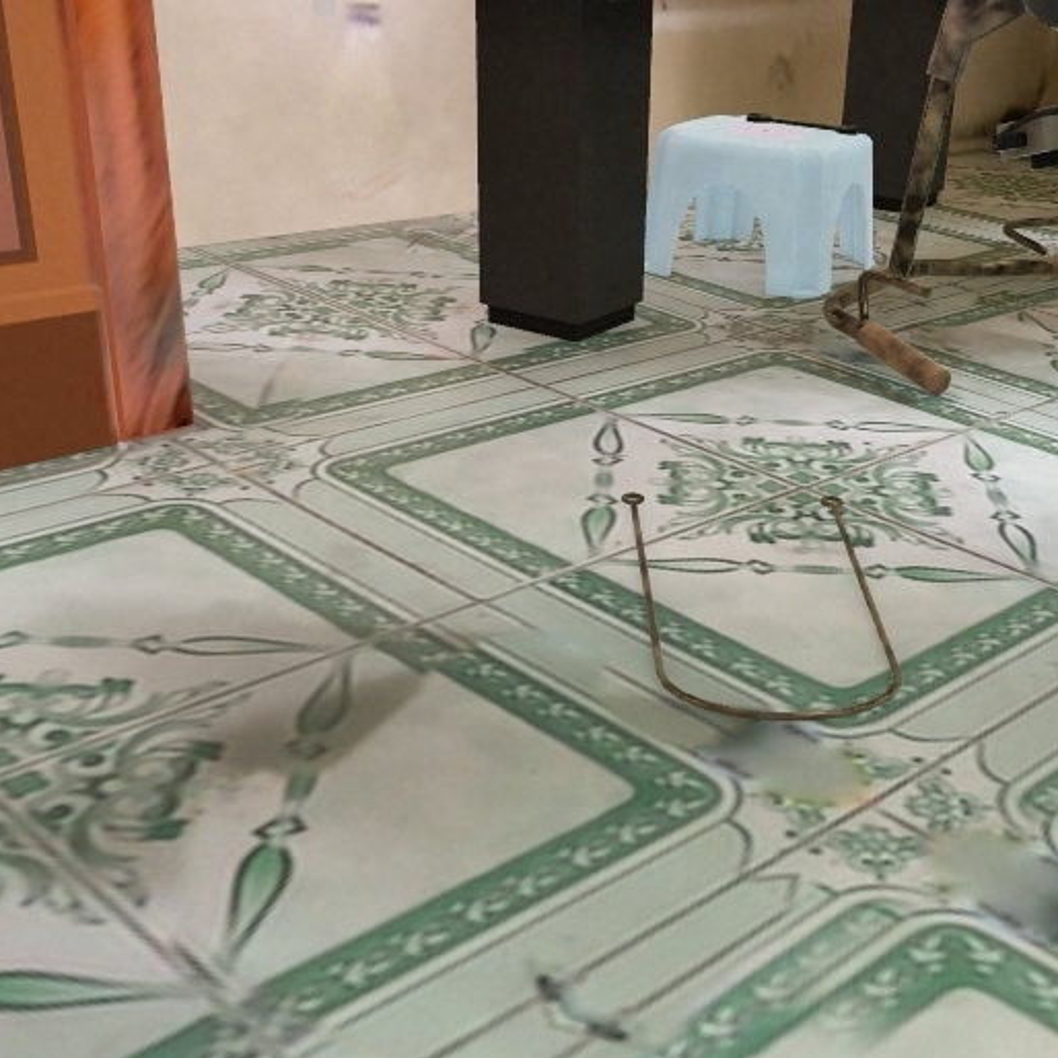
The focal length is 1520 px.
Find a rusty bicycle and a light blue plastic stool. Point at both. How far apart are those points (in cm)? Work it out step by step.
Rusty bicycle: pixel (929, 373), depth ≈ 133.4 cm
Light blue plastic stool: pixel (731, 171), depth ≈ 160.4 cm
Offset in the image plane ≈ 30.8 cm
Depth offset = 160.4 − 133.4 = 27.0 cm
Total distance = √(offset in the image plane² + depth offset²) = √(30.8² + 27.0²) = 41.0 cm
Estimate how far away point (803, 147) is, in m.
1.606
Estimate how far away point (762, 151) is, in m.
1.589
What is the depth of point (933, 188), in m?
2.104
